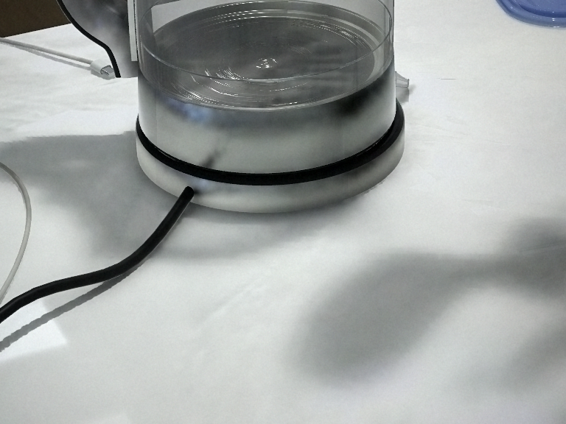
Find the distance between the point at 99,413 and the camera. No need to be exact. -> approx. 0.96 m
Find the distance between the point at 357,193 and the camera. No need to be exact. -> approx. 1.13 m
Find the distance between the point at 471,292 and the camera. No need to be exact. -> approx. 1.04 m
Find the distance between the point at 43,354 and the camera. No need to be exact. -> approx. 1.00 m
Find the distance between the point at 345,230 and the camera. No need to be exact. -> approx. 1.10 m
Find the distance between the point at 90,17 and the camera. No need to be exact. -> approx. 1.15 m
